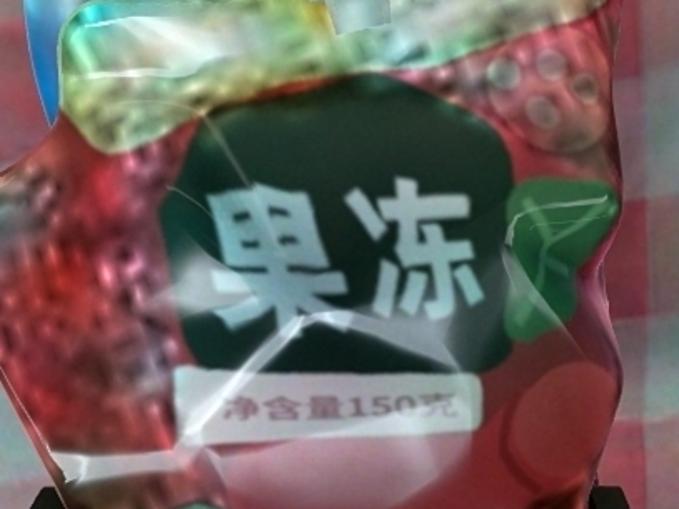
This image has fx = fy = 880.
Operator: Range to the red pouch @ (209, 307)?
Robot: 4.6 inches.
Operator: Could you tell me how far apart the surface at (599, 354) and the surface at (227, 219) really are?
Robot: ~2.2 inches
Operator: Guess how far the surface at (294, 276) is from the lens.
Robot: Looks like 4.5 inches.
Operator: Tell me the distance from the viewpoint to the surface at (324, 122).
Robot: Maybe 4.7 inches.
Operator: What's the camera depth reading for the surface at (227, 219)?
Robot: That's 4.6 inches.
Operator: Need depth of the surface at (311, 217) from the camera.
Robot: It's 4.6 inches away.
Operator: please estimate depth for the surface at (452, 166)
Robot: Depth: 4.6 inches.
